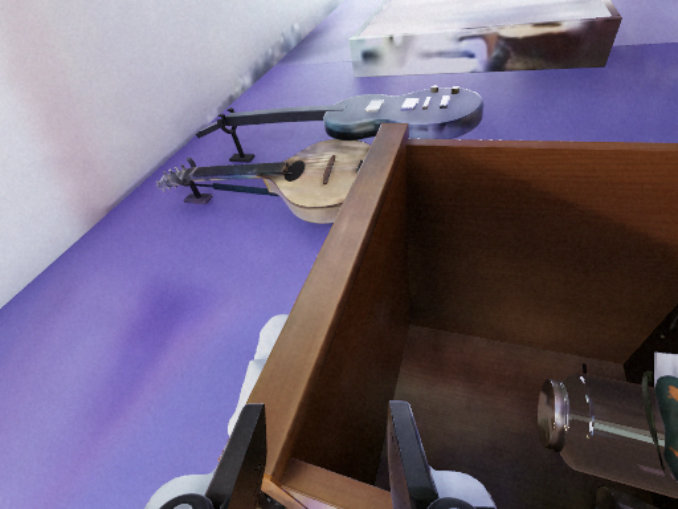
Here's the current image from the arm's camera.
Q: Tell me which of pixel [507, 170] and the black guitar at [366, 118] sits nearer to the lens.
A: pixel [507, 170]
Q: what is distance of the mandolin at [321, 194] to the camera
Use millimeters. Digits only.
A: 863
Q: Answer this for the image: pixel [110, 76] closer to the camera than pixel [420, 475]? Return a boolean.
A: false
Q: Is pixel [521, 77] nearer to the point the photo was taken from than pixel [127, 227]? Return a boolean.
A: false
Q: I want to know how far pixel [489, 137] is from the camera. Use millimeters. Digits only.
A: 1147
Q: Can you measure the black guitar at [366, 118] to the mandolin at [321, 194]? Use millimeters. Digits only.
A: 261
Q: Estimate how far from the lens pixel [450, 43] is. Use millimeters. Digits only.
A: 1463
